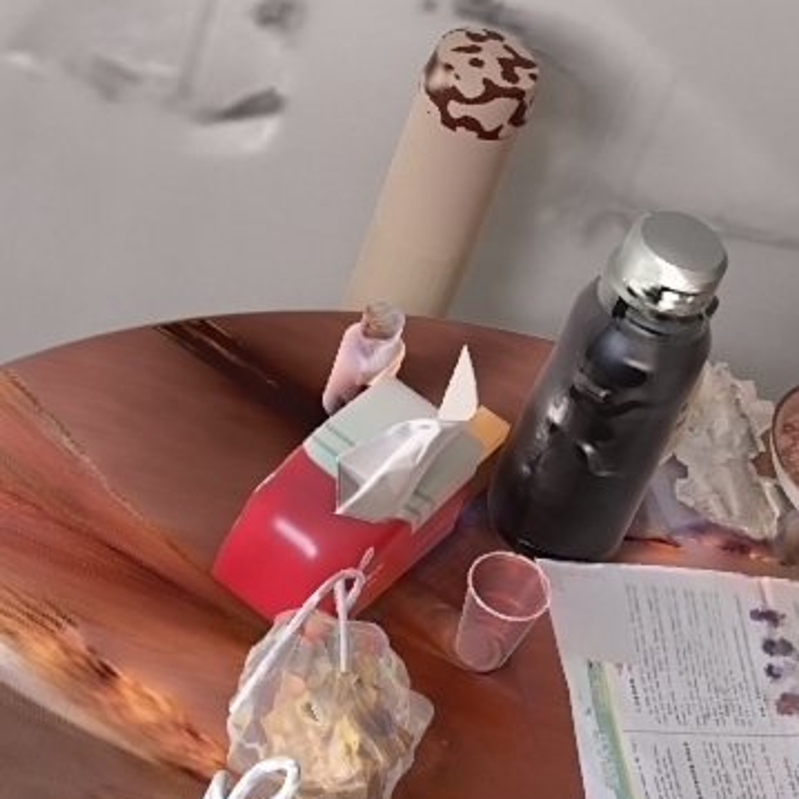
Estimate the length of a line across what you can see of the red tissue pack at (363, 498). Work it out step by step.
Real span ≈ 21.6 cm
Edge pixels: (251, 607), (476, 390)
Span in pixels = √((476 - 251)² + (607 - 390)²) = 313 px
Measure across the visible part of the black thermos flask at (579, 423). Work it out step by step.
Real span ≈ 10.8 cm
Edge pixels: (527, 400), (660, 460)
Span in pixels = √((660 - 527)² + (460 - 400)²) = 146 px
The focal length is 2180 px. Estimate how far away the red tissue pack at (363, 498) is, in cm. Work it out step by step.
Distance = focal length × real span / span in pixels = 2180 × 21.6 / 313 = 150.4 cm
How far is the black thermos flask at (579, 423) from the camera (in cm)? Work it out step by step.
Distance = focal length × real span / span in pixels = 2180 × 10.8 / 146 = 161.3 cm
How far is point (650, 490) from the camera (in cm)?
176.5
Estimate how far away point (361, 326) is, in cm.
165.4
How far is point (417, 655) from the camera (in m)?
1.56
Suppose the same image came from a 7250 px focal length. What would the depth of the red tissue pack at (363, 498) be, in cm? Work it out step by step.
Distance = focal length × real span / span in pixels = 7250 × 21.6 / 313 = 500.3 cm
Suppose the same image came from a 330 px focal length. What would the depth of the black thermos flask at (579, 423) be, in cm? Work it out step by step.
Distance = focal length × real span / span in pixels = 330 × 10.8 / 146 = 24.4 cm
